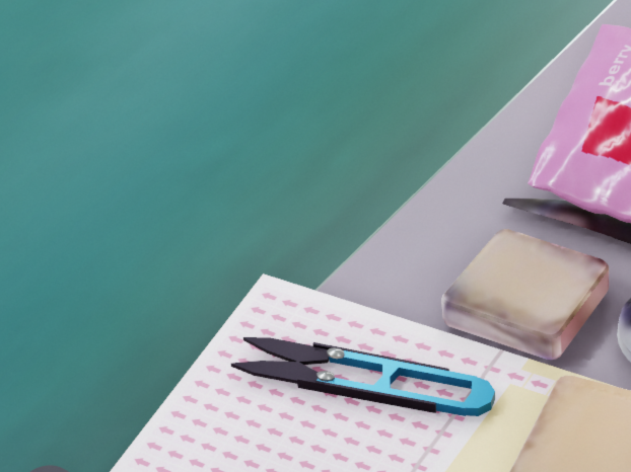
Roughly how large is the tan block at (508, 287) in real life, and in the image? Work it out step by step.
Real span ≈ 5.6 cm
Edges: (462, 272), (590, 314)
Apparent span = √((590 − 462)² + (314 − 272)²) = 135 px
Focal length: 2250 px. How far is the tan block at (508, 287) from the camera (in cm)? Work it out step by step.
Depth = focal length × real span ÷ apparent span = 2250 × 5.6 ÷ 135 = 93.3 cm
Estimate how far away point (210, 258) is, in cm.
101.4
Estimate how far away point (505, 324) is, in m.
0.916
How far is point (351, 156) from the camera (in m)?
1.056
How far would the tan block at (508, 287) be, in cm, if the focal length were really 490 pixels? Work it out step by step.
Depth = focal length × real span ÷ apparent span = 490 × 5.6 ÷ 135 = 20.3 cm
